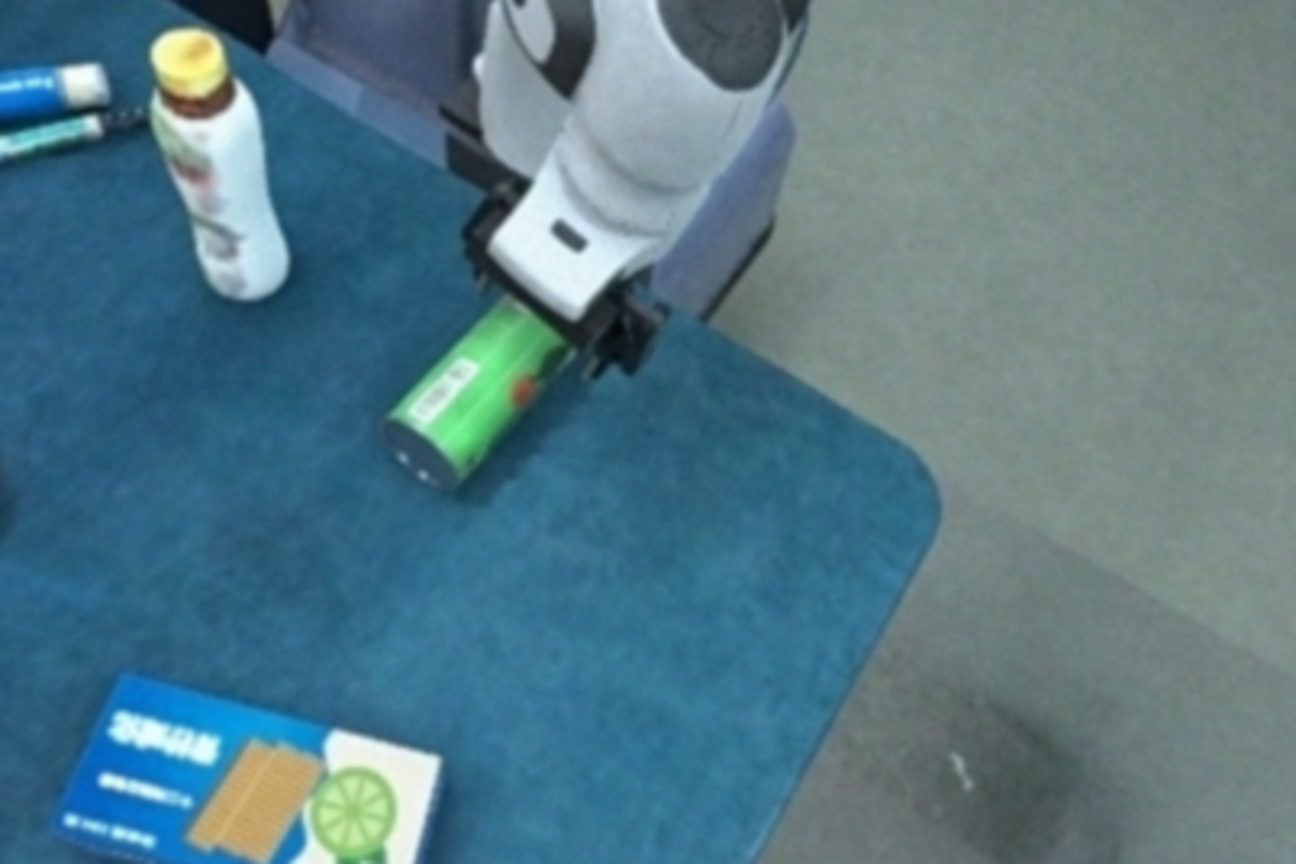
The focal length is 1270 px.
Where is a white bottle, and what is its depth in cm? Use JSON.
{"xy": [220, 156], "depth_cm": 81.0}
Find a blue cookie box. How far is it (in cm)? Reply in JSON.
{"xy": [301, 839], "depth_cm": 72.0}
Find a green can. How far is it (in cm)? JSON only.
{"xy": [420, 423], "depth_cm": 83.8}
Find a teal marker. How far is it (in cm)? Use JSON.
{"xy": [82, 133], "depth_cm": 97.5}
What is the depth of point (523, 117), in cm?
99.1
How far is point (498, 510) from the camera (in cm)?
89.1
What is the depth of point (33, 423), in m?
0.869
